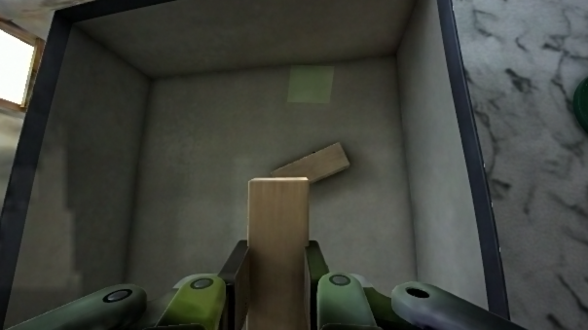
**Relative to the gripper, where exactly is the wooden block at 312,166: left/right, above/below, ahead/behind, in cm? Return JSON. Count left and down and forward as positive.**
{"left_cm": -2.8, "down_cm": -3.8, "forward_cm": 12.9}

